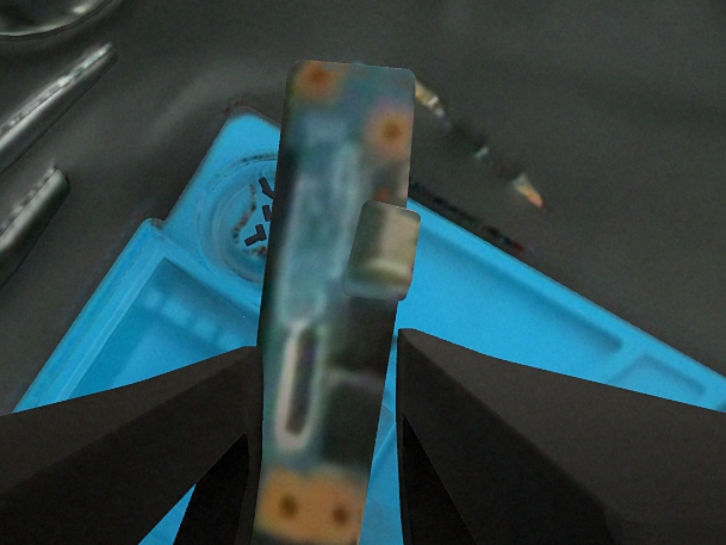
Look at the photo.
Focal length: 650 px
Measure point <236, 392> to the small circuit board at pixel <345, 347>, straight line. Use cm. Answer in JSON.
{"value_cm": 2.5}
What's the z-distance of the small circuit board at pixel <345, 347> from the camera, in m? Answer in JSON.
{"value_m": 0.099}
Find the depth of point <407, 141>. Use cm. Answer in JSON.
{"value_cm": 10.4}
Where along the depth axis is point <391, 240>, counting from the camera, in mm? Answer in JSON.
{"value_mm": 96}
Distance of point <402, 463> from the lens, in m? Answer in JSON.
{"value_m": 0.084}
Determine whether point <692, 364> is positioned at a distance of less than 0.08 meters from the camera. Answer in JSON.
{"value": false}
